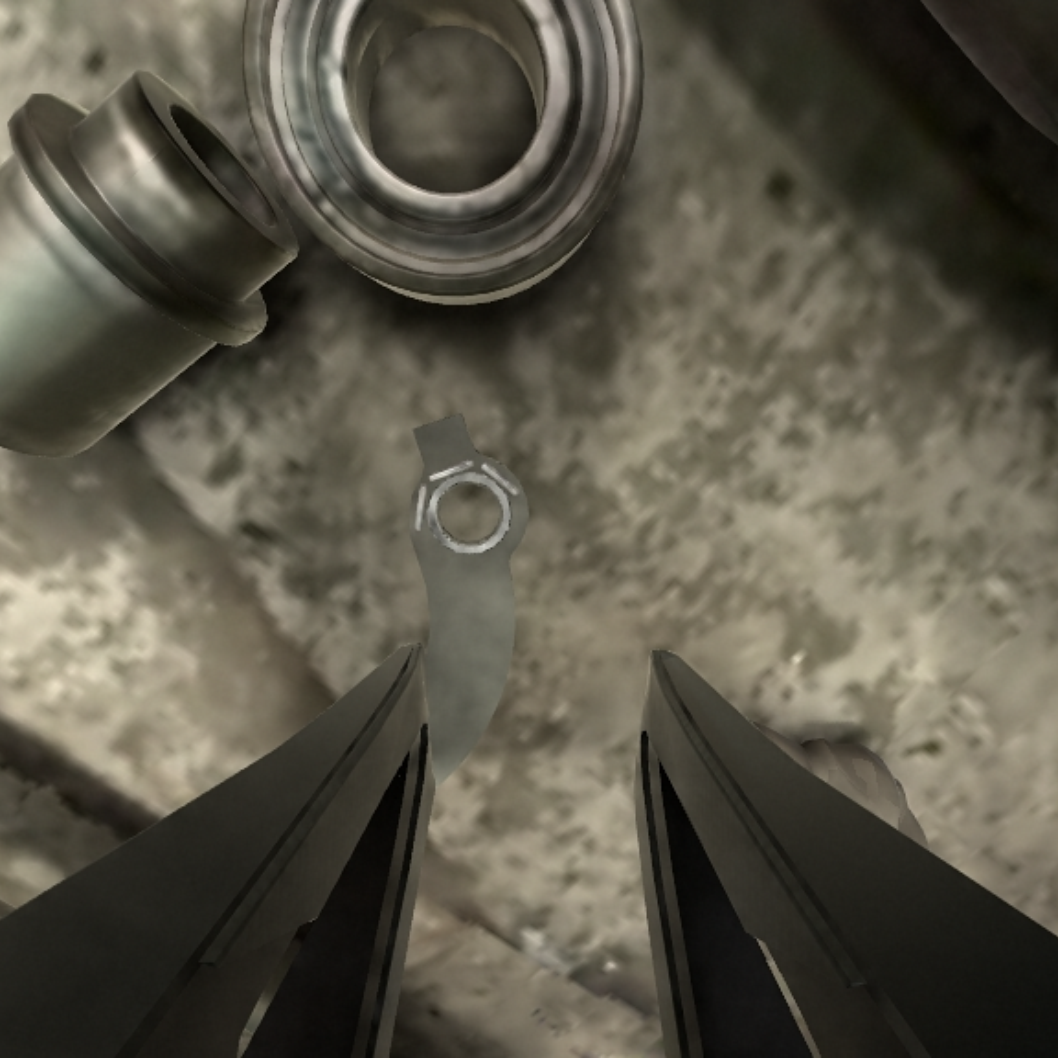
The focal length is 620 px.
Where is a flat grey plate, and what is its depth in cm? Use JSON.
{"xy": [478, 636], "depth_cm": 11.6}
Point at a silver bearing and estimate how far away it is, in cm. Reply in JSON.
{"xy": [302, 142], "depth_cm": 8.2}
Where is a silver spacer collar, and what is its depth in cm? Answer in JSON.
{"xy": [131, 217], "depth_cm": 7.0}
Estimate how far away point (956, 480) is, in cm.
11.4
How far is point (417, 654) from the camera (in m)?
0.091
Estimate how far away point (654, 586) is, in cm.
11.7
